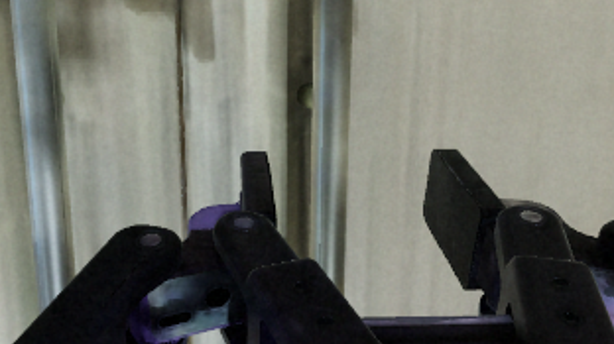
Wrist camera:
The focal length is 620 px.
Tell me how far into the scene pixel (61, 177) sits, measured from the camera.
[a] 9.2 cm [b] 17.6 cm

[b] 17.6 cm

Give me the range from the camera to pixel (150, 69).
[a] 74.9 cm [b] 31.7 cm [c] 20.6 cm [d] 48.7 cm

[c] 20.6 cm

Does pixel (229, 44) or pixel (30, 87) sit farther from the camera?
[a] pixel (30, 87) [b] pixel (229, 44)

[b] pixel (229, 44)

